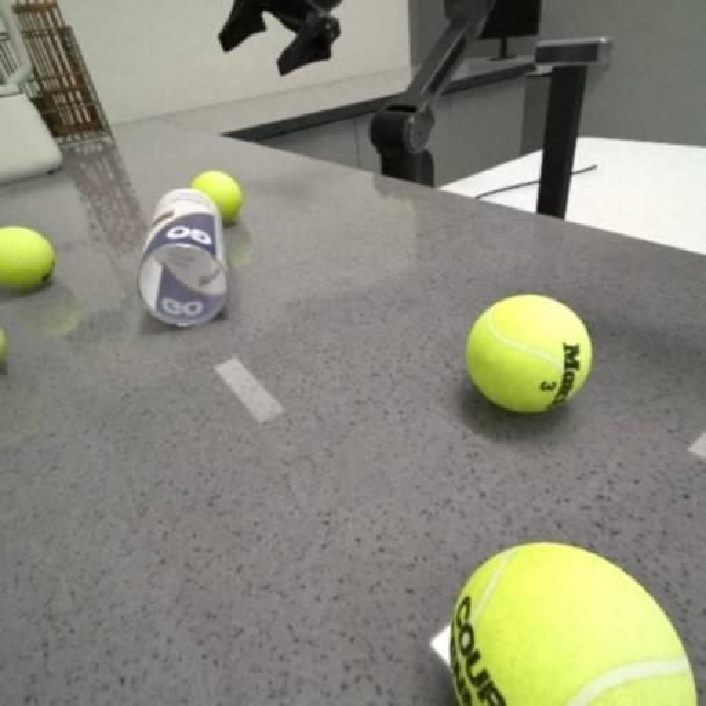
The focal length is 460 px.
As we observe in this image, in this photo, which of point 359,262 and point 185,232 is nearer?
point 185,232

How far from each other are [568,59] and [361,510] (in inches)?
22.32

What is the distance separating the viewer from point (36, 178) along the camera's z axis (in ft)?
3.497

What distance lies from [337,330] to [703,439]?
247 mm

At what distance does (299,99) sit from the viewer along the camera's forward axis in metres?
1.728

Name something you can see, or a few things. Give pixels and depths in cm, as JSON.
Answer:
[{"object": "tennis ball can", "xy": [184, 221], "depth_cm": 42.2}, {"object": "wire rack", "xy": [109, 133], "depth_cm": 140.4}]

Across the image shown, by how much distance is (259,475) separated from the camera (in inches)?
10.27

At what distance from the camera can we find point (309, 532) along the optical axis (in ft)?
0.744

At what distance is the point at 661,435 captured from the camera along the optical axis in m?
0.251

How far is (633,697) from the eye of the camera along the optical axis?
111mm

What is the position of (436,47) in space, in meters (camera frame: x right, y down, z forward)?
(0.146, -0.533, 0.806)

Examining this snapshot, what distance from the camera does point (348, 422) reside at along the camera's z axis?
0.287 meters

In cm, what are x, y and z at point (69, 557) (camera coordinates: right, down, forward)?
(-14.2, 10.3, 23.1)

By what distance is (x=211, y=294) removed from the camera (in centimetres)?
45.1

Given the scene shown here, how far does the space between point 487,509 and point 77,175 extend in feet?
3.803

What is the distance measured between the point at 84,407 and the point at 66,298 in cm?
21.8

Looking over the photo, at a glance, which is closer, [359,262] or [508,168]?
[359,262]

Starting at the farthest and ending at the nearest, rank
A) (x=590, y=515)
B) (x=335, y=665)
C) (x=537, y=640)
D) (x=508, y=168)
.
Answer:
(x=508, y=168), (x=590, y=515), (x=335, y=665), (x=537, y=640)
